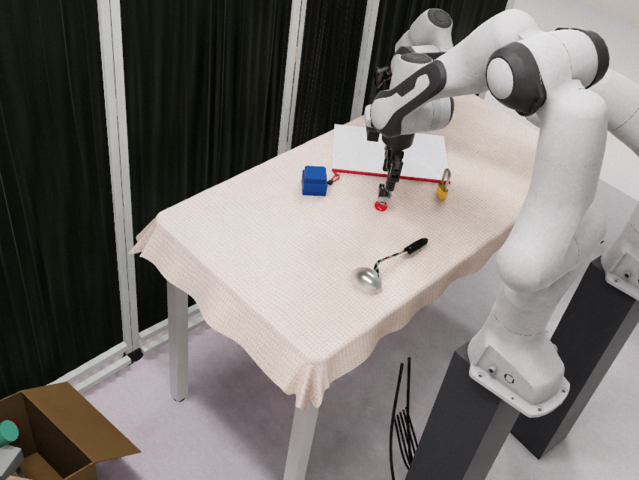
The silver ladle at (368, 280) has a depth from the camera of 1.7 m.
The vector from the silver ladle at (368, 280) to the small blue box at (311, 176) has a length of 0.4 m.
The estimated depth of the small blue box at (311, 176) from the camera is 1.9 m.
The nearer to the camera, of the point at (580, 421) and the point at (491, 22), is the point at (491, 22).
